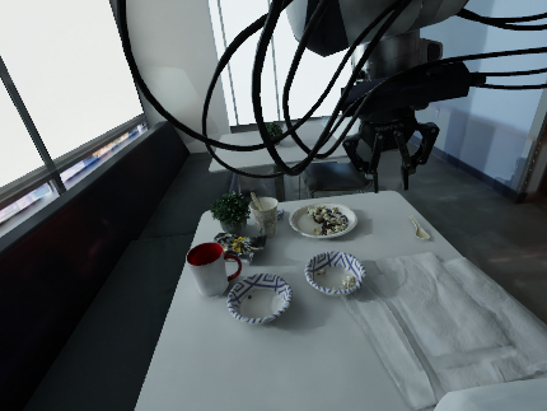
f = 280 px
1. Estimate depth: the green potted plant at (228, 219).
35.5 inches
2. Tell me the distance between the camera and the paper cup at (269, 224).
34.2 inches
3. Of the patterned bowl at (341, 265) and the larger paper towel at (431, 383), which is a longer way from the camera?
the patterned bowl
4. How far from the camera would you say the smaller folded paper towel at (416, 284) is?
26.4 inches
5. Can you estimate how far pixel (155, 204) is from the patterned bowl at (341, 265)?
54.0 inches
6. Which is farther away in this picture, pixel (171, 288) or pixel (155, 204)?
pixel (155, 204)
